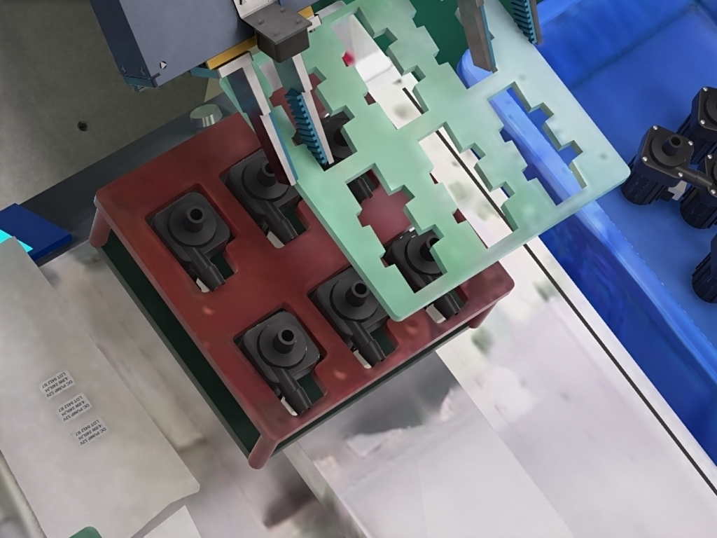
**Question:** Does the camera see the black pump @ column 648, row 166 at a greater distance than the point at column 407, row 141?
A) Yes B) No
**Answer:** A

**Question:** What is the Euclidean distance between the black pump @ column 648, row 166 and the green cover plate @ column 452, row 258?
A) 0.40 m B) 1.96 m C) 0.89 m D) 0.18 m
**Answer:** A

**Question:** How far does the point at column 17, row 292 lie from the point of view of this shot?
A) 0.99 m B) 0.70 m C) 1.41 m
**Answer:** C

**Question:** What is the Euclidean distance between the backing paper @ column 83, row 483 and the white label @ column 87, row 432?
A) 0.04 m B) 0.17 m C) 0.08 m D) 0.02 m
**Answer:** A

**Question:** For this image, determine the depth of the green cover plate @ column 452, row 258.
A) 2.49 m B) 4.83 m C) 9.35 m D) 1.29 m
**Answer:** D

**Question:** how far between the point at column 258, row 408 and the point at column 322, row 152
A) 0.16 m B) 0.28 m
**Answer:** A

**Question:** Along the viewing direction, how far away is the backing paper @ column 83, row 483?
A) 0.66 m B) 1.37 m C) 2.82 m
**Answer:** B

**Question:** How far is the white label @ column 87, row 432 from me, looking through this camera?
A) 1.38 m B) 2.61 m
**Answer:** A

